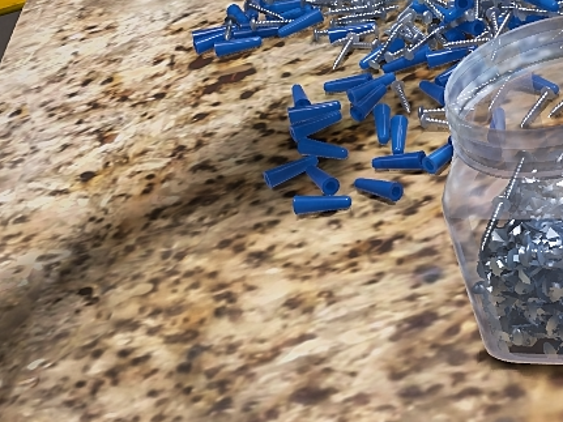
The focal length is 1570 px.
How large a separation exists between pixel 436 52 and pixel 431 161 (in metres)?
0.109

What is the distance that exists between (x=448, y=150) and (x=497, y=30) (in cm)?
10.8

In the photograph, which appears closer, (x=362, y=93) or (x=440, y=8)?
(x=362, y=93)

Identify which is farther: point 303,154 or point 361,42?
point 361,42

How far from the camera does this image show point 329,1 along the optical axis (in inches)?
36.92

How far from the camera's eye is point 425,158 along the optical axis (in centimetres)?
75.5

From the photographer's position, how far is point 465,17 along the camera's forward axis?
84.4 centimetres

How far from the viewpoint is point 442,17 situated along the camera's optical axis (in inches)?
34.70

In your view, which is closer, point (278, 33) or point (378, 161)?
point (378, 161)

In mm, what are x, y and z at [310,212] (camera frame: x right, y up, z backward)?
(14, -1, -760)

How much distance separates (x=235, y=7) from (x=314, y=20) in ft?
0.208

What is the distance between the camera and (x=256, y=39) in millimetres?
933

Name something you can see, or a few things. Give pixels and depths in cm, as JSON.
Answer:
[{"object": "blue anchor", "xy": [397, 162], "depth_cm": 76.5}]

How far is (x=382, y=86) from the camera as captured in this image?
2.737ft

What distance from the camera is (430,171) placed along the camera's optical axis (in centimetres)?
75.7

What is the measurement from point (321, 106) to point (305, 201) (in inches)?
3.69

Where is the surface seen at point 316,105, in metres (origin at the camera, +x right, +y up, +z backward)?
(0.019, 0.056, -0.837)

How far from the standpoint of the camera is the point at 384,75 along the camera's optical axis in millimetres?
843
